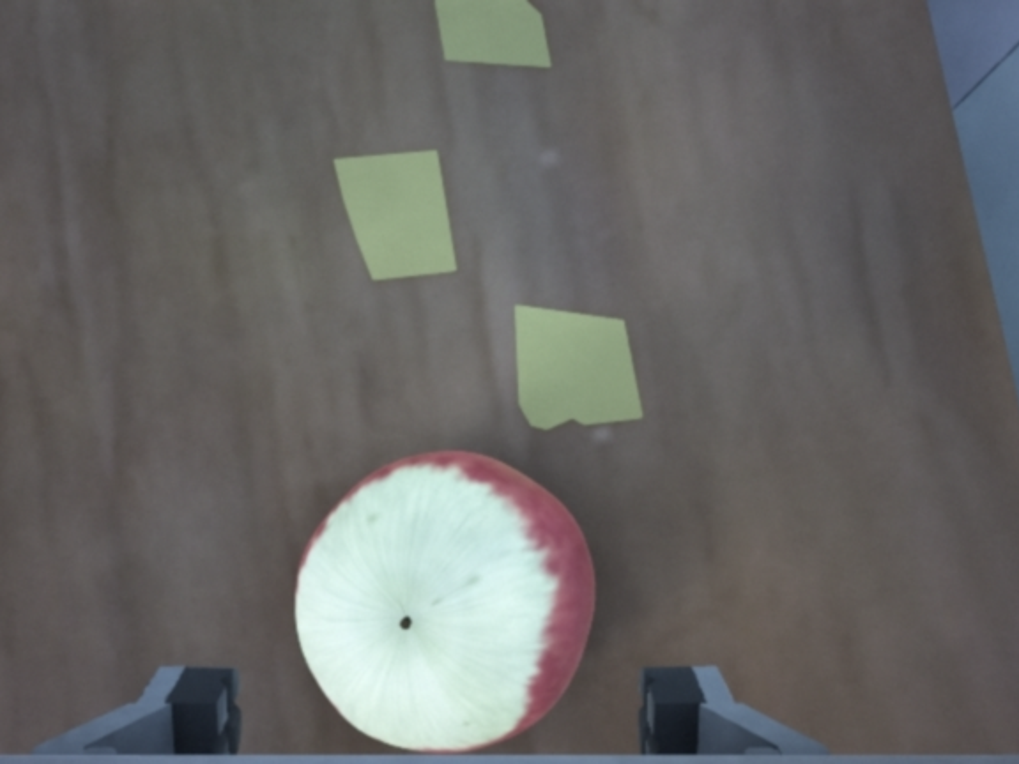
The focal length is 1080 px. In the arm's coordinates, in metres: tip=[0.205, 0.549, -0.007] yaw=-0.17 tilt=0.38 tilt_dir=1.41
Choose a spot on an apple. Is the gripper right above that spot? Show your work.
Apple: pixel (487, 642)
Spot straight below the gripper: (445, 681)
Offset right in the picture ~ 0.010 m
Offset up in the picture ~ 0.009 m
Picture right, in the arm's axes = (cos(yaw), sin(yaw)) = (cos(-0.17), sin(-0.17)) = (0.986, -0.169)
Picture up, in the arm's axes = (-sin(yaw), cos(yaw)) = (0.169, 0.986)
Move = offset right * picture right + offset up * picture up = 0.010 * (0.986, -0.169) + 0.009 * (0.169, 0.986) = (0.011, 0.007) m
Goal = tip + move = (0.205, 0.549) + (0.011, 0.007) = (0.216, 0.556) m
Length of the move = sqrt(0.011**2 + 0.007**2) = 0.013 m
Lined up (within 0.02 m)? 0.013 < 0.02, so yes
